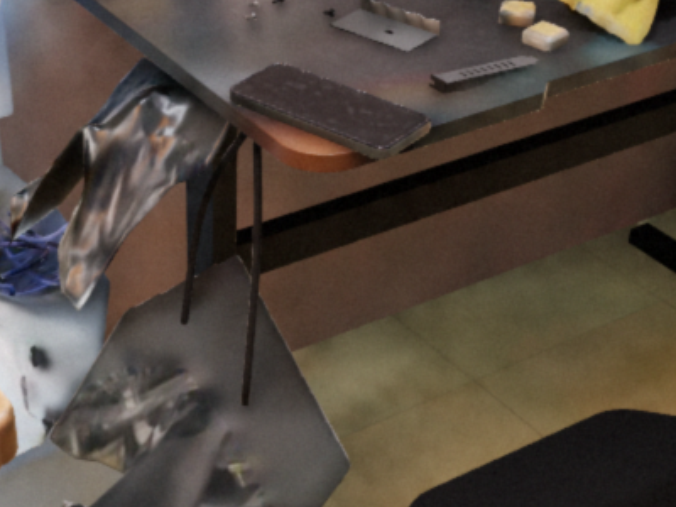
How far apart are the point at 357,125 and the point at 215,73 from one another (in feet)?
0.555

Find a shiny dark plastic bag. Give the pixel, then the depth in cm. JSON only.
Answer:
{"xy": [139, 142], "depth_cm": 124.9}

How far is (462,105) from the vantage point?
1.205 meters

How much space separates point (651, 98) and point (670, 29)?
511mm

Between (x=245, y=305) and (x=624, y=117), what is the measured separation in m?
0.696

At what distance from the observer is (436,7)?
4.528 ft

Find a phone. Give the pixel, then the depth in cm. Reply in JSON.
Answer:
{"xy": [266, 90], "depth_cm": 118.6}

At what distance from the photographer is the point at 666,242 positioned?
240.1cm

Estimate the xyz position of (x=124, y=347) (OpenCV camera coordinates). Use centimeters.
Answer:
(-20.8, 9.1, 131.3)

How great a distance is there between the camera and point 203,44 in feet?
4.217

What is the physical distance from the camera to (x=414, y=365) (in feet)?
6.958

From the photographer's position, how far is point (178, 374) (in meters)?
1.306

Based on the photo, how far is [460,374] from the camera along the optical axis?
6.921 feet

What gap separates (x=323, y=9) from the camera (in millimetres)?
1365

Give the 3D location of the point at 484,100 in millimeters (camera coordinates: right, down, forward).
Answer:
(127, -134, 1215)

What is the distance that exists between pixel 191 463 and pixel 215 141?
294 millimetres
